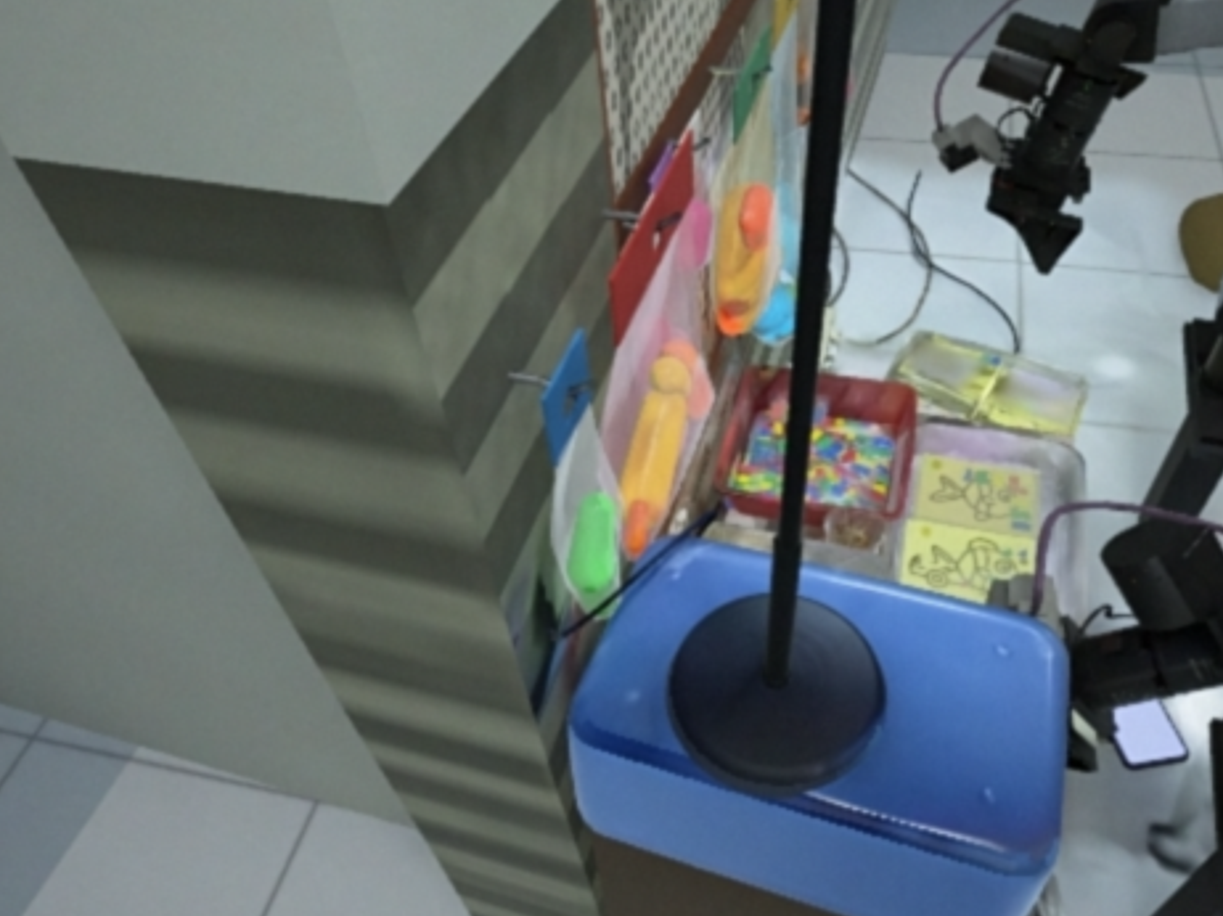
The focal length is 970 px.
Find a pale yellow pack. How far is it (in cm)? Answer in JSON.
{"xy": [1012, 488], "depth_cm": 100.0}
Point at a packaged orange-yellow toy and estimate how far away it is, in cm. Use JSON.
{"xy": [668, 356], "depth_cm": 55.5}
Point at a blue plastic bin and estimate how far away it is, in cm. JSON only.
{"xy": [898, 859], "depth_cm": 46.9}
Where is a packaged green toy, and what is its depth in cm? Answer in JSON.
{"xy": [575, 525], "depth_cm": 47.6}
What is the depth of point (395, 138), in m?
0.305
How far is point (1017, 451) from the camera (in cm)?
103.6
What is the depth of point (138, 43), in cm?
29.1
